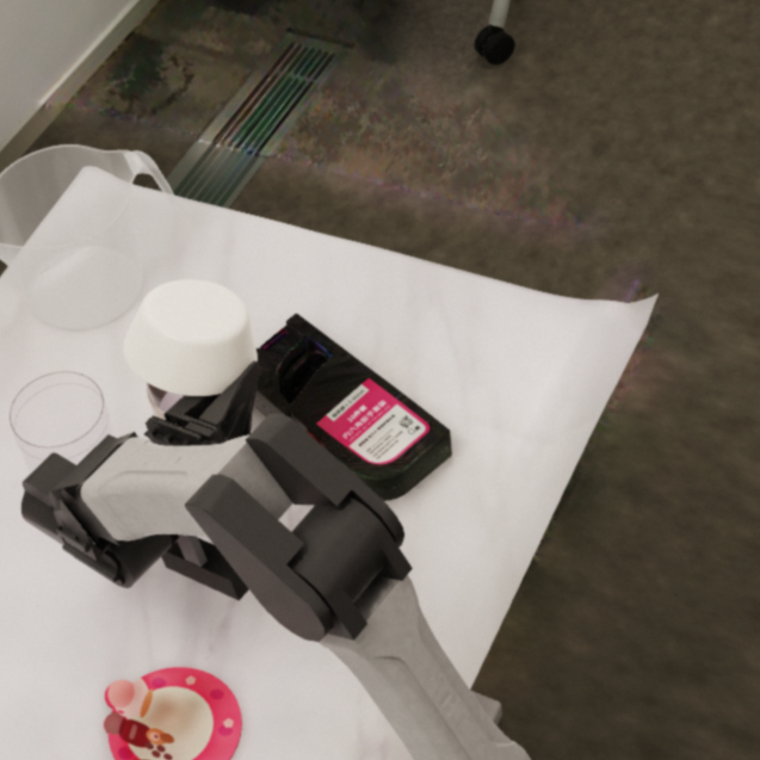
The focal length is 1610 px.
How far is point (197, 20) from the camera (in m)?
3.205
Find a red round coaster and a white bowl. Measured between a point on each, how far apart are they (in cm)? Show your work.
Red round coaster: at (181, 752), depth ≈ 134.7 cm
White bowl: at (173, 350), depth ≈ 134.3 cm
Offset across the image ≈ 33.6 cm
Depth offset = 134.7 − 134.3 = 0.4 cm
Total distance = √(offset across the image² + depth offset²) = √(33.6² + 0.4²) = 33.6 cm
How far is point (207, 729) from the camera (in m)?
1.360
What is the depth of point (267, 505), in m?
1.094
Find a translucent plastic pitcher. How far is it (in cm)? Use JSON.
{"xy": [74, 239], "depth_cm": 176.4}
